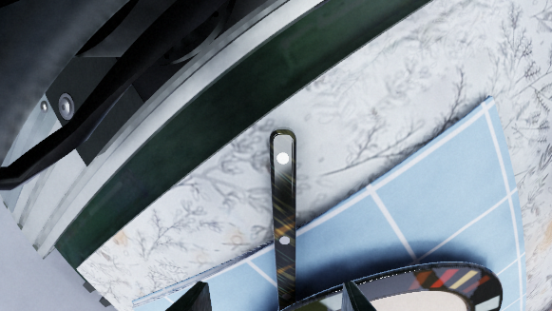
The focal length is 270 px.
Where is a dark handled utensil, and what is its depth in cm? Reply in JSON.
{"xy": [283, 137], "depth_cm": 11.6}
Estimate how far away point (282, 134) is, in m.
0.116
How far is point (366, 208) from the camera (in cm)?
13.4
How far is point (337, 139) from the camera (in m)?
0.131
